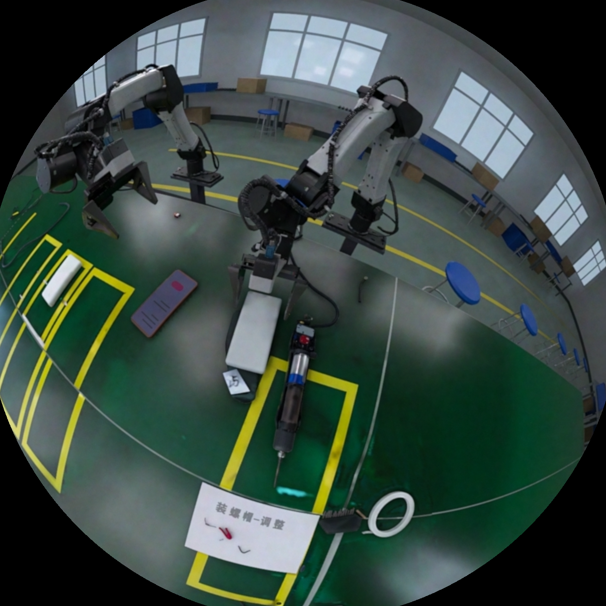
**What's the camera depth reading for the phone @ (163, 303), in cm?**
39 cm

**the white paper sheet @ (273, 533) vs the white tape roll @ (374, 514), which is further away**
The white tape roll

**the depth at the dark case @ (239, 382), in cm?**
35 cm

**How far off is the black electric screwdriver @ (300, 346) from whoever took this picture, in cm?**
39 cm

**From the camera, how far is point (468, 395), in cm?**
43 cm

